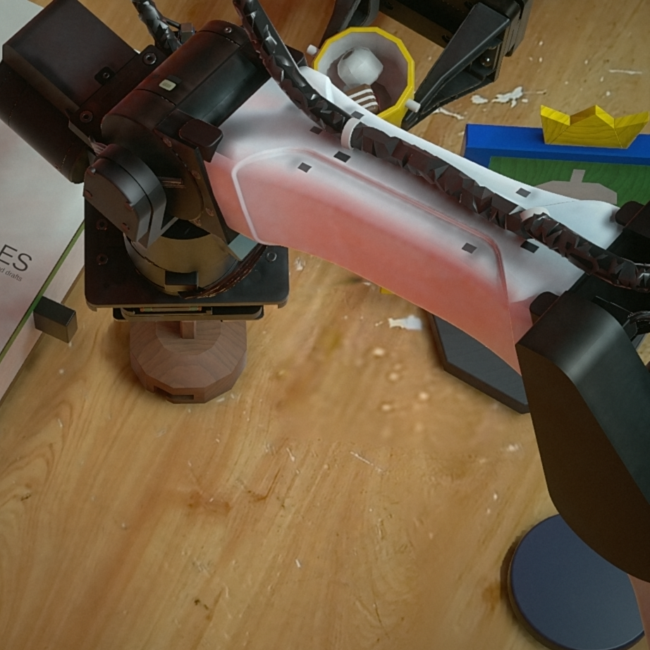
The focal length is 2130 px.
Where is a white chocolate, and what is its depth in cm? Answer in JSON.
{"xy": [362, 59], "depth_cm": 117.9}
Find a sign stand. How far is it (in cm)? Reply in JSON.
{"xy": [600, 135], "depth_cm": 107.2}
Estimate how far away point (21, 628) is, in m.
1.16
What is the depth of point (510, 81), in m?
1.33
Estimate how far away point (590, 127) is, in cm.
106.6
